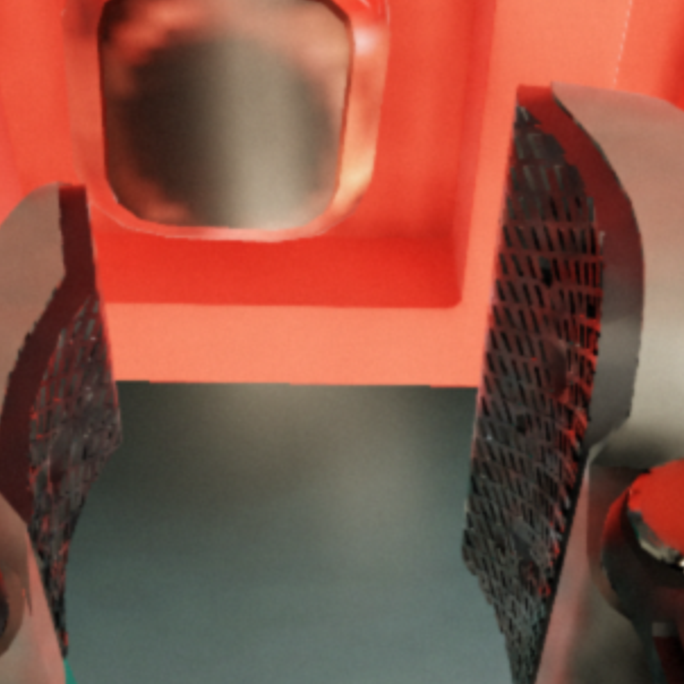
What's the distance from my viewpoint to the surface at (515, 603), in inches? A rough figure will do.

5 in

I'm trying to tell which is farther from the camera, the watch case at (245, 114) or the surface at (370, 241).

the surface at (370, 241)

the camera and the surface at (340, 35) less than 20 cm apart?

yes

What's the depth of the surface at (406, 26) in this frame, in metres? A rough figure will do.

0.14 m

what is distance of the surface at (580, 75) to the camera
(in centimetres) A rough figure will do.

13 cm

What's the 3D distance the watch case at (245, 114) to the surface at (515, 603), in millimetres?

56 mm

